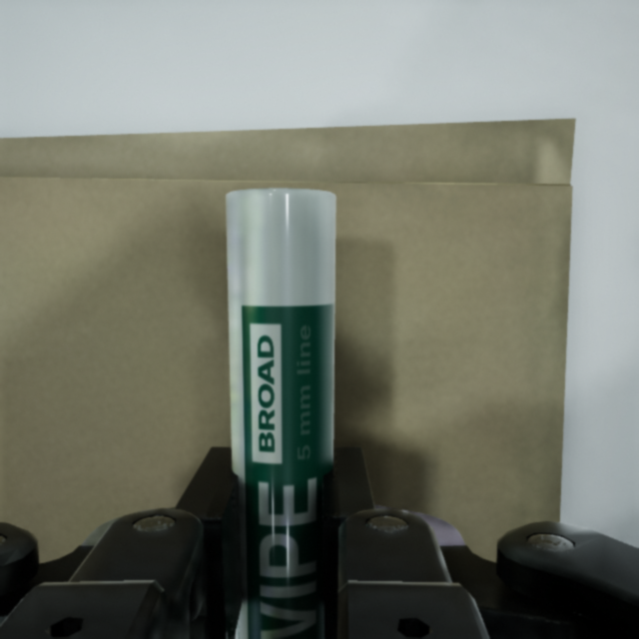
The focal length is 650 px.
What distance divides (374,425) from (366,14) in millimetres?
99

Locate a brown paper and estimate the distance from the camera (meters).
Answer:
(460, 150), 0.155 meters

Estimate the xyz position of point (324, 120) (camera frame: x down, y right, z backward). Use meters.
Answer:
(-0.048, 0.001, -0.157)

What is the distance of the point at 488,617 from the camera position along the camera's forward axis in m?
0.072

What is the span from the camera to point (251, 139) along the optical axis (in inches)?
6.11

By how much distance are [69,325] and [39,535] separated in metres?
0.054

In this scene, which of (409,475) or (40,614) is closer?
(40,614)

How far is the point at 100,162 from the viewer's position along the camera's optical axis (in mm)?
156

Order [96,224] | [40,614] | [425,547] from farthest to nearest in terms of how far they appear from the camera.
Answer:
[96,224]
[425,547]
[40,614]

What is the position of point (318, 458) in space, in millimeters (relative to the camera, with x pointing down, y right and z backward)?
(23, 0, -105)

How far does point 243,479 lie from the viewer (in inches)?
4.16

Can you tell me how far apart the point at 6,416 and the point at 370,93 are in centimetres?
11.9

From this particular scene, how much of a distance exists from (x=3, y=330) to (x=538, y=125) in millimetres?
138

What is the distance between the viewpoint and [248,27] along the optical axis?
0.506 feet

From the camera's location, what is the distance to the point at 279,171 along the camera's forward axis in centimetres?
15.6

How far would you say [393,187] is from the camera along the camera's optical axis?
0.504 ft

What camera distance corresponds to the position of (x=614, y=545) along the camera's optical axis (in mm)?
74
